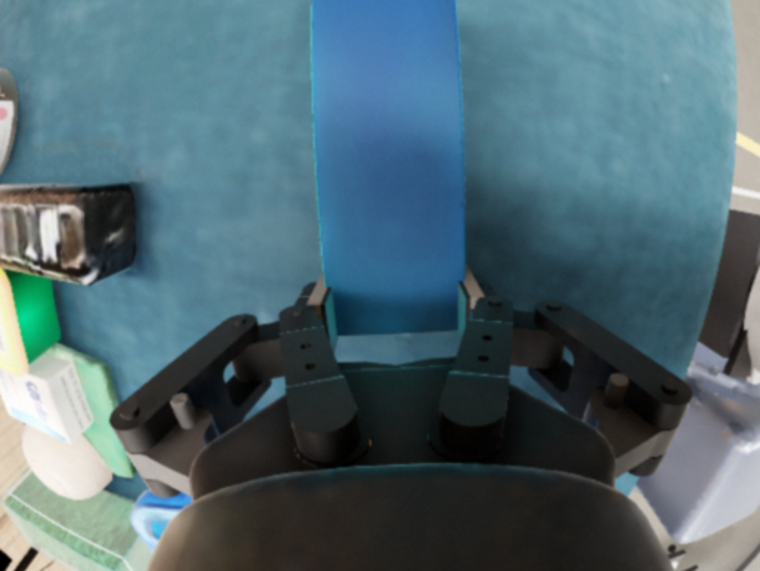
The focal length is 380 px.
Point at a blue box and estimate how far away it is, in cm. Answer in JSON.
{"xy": [405, 102], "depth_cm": 12.1}
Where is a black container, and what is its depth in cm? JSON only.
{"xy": [48, 218], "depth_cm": 15.4}
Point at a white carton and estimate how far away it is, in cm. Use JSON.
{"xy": [52, 380], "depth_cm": 20.0}
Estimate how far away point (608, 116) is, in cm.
20.7
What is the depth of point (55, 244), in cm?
15.8
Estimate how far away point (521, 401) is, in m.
0.073
